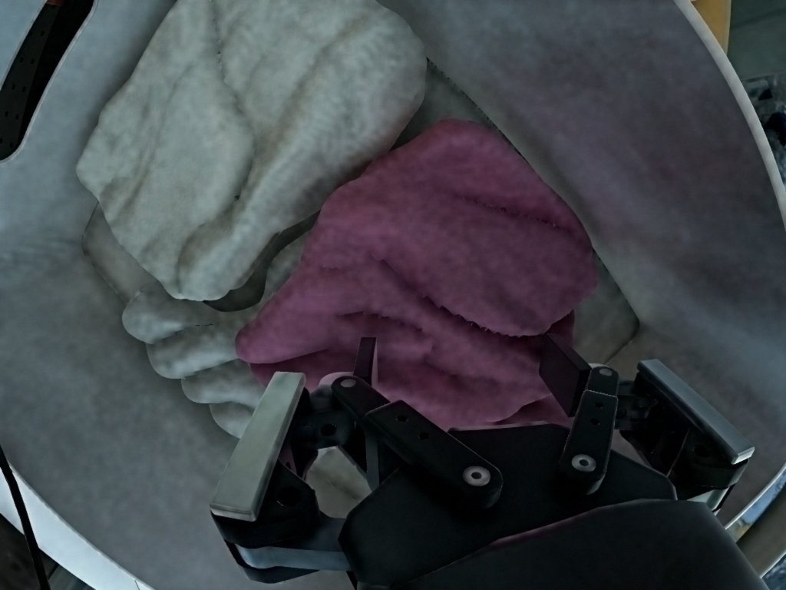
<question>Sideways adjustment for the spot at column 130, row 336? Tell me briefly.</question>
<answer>About 22 centimetres left.</answer>
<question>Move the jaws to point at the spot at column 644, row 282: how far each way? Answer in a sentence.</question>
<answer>Move the gripper 11 centimetres right and 3 centimetres up.</answer>
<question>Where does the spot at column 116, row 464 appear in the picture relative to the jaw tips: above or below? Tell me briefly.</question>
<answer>In the picture, the spot at column 116, row 464 is below the jaw tips.</answer>
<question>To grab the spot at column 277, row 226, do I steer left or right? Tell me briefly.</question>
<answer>left</answer>
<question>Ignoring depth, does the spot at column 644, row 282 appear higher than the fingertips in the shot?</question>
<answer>Yes.</answer>
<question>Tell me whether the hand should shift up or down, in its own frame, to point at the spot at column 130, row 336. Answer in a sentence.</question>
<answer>To aim directly at the spot at column 130, row 336, the end effector must shift, in its own frame, down.</answer>
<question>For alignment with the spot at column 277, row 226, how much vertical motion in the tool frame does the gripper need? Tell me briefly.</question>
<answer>Estimate: 6 centimetres up.</answer>
